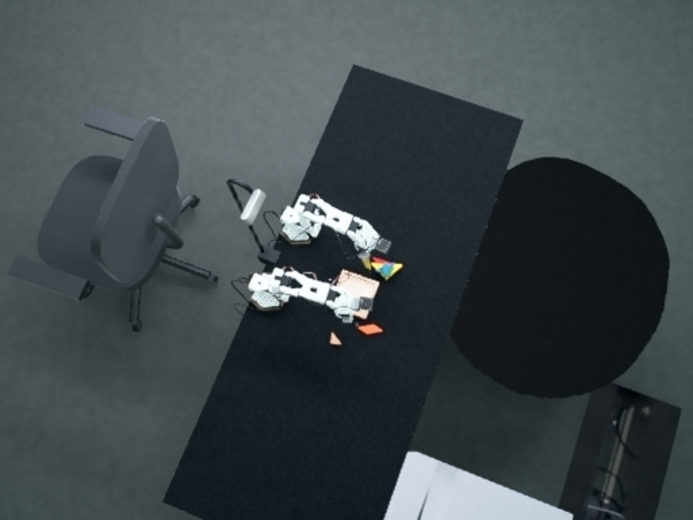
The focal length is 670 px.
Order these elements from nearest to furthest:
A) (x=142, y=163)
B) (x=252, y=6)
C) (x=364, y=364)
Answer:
(x=142, y=163), (x=364, y=364), (x=252, y=6)

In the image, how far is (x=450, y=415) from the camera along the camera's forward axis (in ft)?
8.90

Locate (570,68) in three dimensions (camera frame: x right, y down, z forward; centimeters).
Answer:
(105.1, -89.9, 314.1)

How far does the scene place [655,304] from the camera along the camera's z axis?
88.08 inches

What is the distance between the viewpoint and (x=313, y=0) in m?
3.28

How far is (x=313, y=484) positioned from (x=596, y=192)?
1377 mm

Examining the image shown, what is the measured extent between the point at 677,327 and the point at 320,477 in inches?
67.72

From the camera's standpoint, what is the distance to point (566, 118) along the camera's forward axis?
3.07 metres

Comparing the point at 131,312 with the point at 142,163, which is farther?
the point at 131,312

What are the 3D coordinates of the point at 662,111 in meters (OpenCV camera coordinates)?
(1.448, -0.679, 3.068)

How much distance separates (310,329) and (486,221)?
66.2 centimetres

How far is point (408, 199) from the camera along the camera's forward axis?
2.18 m

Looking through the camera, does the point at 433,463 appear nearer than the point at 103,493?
Yes

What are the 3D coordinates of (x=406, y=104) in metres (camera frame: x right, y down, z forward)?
(0.205, -0.527, 2.277)

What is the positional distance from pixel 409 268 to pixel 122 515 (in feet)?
5.07

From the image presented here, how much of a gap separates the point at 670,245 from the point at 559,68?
961 millimetres

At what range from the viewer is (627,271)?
7.458 feet

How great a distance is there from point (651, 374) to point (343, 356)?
1.45 meters

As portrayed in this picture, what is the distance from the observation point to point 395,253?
213.1 cm

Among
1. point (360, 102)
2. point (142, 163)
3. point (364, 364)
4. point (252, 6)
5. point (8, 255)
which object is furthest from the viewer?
point (252, 6)

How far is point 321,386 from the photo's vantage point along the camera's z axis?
2020mm

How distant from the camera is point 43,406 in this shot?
2758mm

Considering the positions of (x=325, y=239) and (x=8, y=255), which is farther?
(x=8, y=255)
